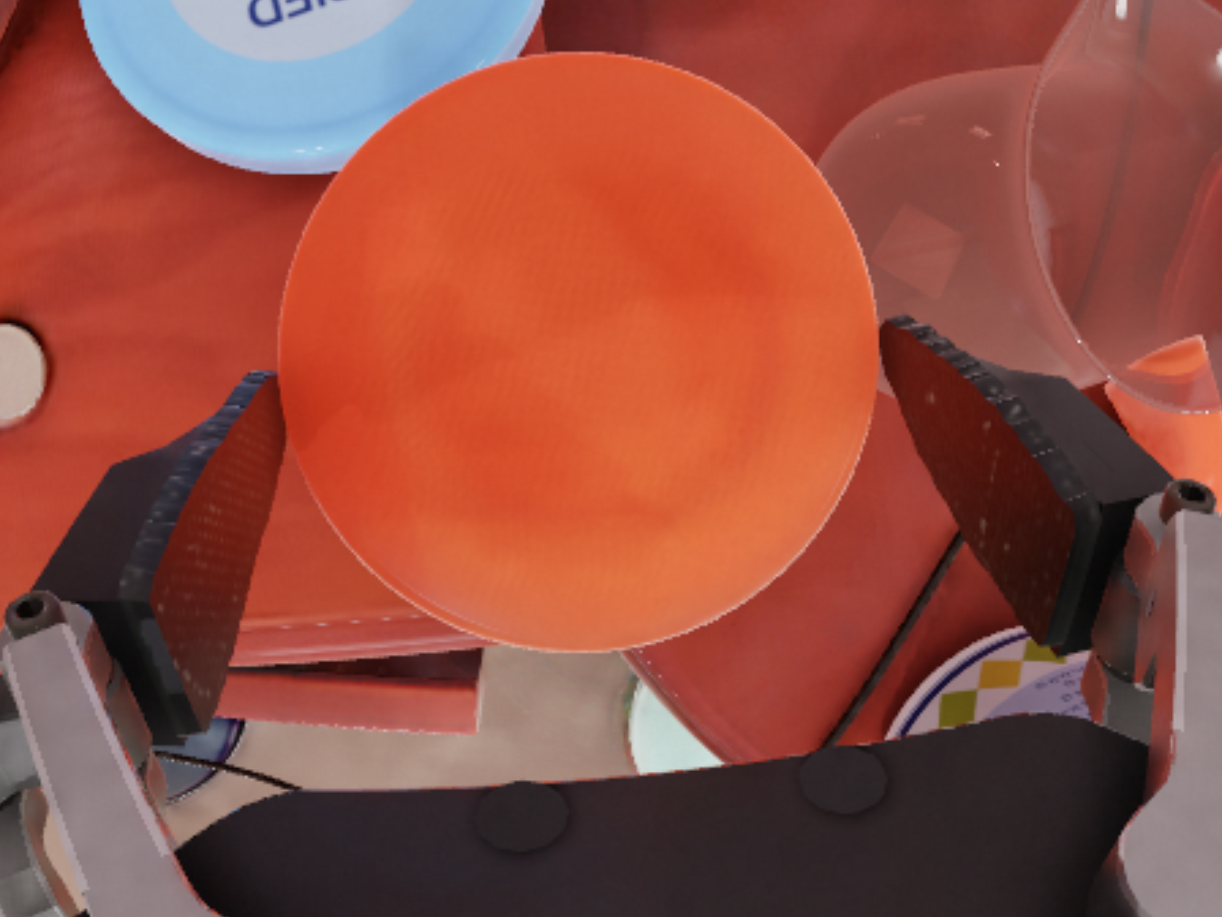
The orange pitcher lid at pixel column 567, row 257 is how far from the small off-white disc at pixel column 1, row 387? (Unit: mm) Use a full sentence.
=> In the real scene, the small off-white disc at pixel column 1, row 387 and the orange pitcher lid at pixel column 567, row 257 are separated by 163 mm, point to point.
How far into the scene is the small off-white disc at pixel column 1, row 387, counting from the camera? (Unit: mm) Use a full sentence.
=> From the viewpoint of this photo, the small off-white disc at pixel column 1, row 387 is 213 mm away.
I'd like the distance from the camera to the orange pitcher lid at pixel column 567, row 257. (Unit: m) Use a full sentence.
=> Seen from the camera, the orange pitcher lid at pixel column 567, row 257 lies at a depth of 0.127 m.
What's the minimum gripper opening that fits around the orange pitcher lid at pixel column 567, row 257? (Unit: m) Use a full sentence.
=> The span of the orange pitcher lid at pixel column 567, row 257 from edge to edge is 0.086 m.
